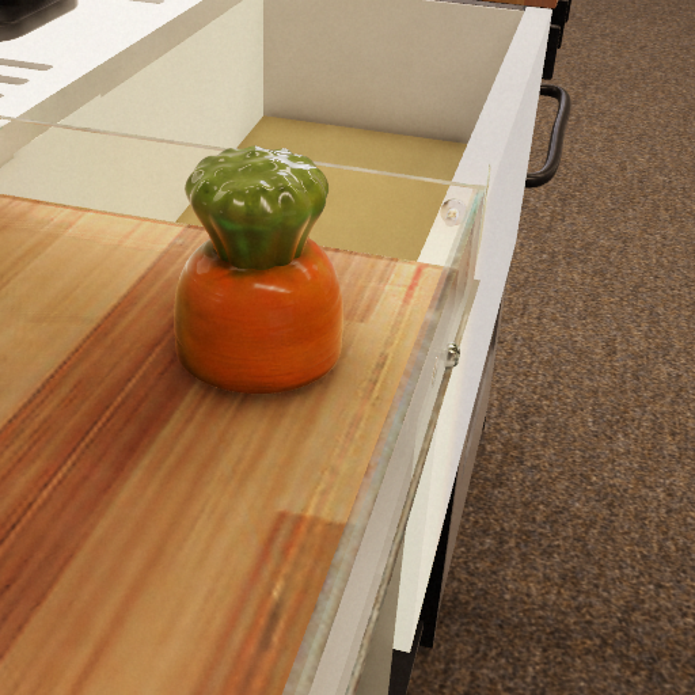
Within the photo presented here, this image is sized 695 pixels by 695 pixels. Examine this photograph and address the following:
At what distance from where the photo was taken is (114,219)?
10.95 inches

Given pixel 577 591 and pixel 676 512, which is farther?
pixel 676 512

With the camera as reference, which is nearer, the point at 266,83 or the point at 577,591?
the point at 266,83

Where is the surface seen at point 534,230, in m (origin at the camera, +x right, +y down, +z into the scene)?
(0.280, -0.176, 1.488)

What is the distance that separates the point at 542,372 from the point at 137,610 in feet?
3.419

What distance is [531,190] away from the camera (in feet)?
5.277

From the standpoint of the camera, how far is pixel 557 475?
1.013 meters

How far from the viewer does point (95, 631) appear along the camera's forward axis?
6.17 inches

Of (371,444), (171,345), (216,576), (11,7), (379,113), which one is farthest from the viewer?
(379,113)

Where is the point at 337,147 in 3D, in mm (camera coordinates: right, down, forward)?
(-6, -115, 572)

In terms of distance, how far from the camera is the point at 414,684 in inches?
31.07

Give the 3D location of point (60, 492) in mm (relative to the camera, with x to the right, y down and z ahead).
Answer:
(-53, 27, 183)

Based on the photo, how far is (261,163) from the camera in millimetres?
198

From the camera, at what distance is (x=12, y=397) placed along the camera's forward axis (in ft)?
0.679

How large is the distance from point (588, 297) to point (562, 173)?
42.3 cm

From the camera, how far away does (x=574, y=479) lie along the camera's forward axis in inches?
39.71

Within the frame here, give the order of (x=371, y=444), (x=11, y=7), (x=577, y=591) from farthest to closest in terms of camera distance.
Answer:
1. (x=577, y=591)
2. (x=11, y=7)
3. (x=371, y=444)

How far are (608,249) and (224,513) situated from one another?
134.0 centimetres

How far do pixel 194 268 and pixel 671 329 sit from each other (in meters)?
1.148

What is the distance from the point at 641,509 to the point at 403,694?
0.353 m

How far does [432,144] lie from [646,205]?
1095 mm

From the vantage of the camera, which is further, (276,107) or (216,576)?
(276,107)

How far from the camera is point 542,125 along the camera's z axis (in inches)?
73.33
